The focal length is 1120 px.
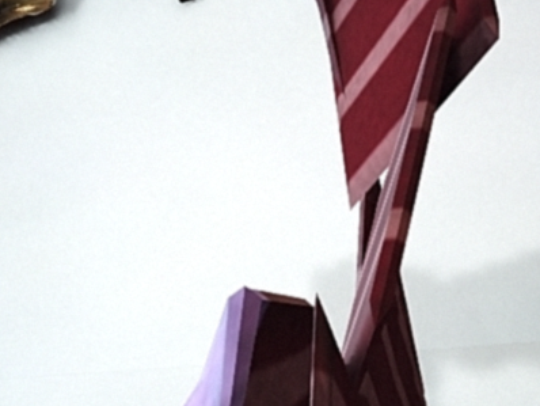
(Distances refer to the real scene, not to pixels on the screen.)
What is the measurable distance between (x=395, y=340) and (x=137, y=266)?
1.745 feet

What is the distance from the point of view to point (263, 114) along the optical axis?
95.2 cm

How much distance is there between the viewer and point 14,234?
0.919 meters

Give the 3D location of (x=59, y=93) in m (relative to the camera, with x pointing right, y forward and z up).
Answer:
(-0.197, 1.050, 0.103)

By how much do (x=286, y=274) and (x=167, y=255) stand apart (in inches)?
4.02

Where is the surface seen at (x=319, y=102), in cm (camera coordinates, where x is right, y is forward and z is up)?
(4.2, 94.5, 8.5)

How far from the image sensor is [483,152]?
85.3 cm

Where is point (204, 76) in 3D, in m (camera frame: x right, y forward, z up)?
(-0.059, 1.012, 0.114)

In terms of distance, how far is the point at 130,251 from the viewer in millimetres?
869

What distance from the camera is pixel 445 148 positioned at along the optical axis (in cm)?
86.6

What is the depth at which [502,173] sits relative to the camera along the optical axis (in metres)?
0.832

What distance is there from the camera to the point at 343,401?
0.195 metres

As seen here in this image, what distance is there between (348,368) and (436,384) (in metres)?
0.511

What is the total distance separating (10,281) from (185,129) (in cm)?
20.0

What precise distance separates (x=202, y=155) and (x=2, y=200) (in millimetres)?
178

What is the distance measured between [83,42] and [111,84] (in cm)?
8.8

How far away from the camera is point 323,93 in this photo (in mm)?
953

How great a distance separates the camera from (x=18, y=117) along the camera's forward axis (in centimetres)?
103.7
